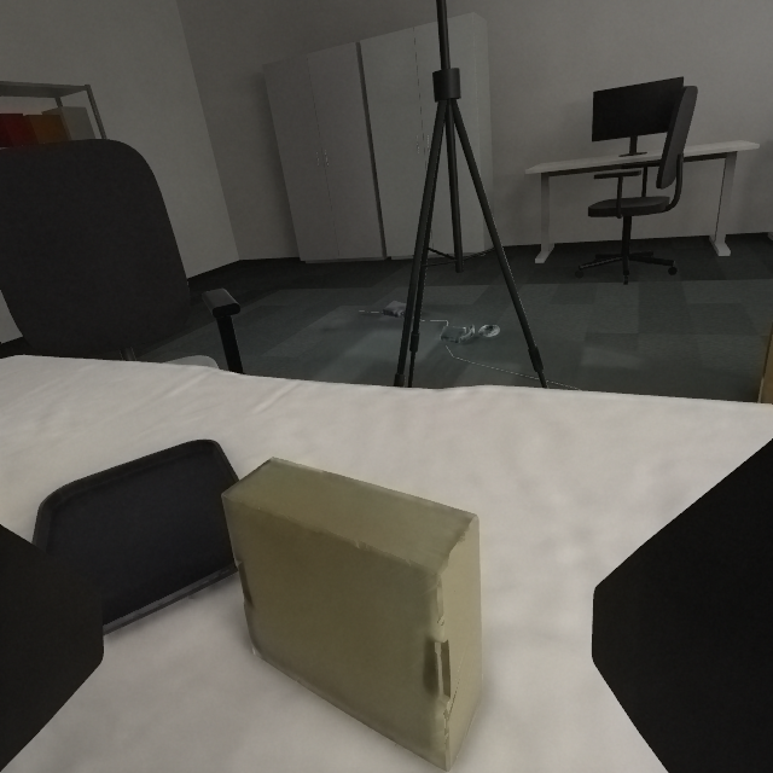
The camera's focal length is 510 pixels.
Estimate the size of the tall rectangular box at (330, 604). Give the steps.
Real size ≈ 12.4 cm
Edge pixels: (240, 579), (481, 648)
Apparent size = sqrt((481 - 240)^2 + (648 - 579)^2) = 251 px
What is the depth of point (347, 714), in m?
0.25
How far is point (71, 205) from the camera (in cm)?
137.1
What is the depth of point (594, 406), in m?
0.49
